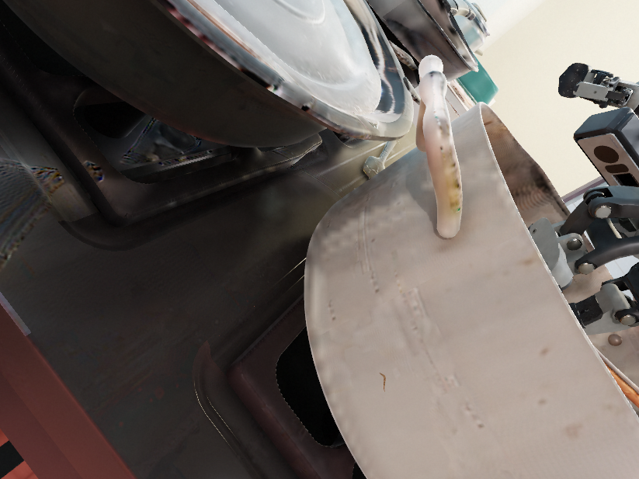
Operator: Tell me how far into the scene pixel (140, 60) sits, measured from the camera. (in centimetres)
Robot: It's roughly 22.0 centimetres from the lens.
Operator: If I drew a straight line from pixel (73, 51) to pixel (390, 58), how long would it be? (in centimetres)
Robot: About 30.7 centimetres apart.
Operator: Who's farther from the camera here, pixel (390, 58) or pixel (460, 17)?
Robot: Pixel (460, 17) lies farther out.
Operator: farther from camera: pixel (481, 179) or pixel (159, 206)?
Robot: My answer is pixel (159, 206).
Operator: How far off is pixel (73, 51) from whoever took this picture? (in centimetres)
Robot: Close to 23.4 centimetres.
Operator: How far off is pixel (542, 192) from whoever took this picture? (in centimetres)
Robot: The camera is 43.4 centimetres from pixel (542, 192).
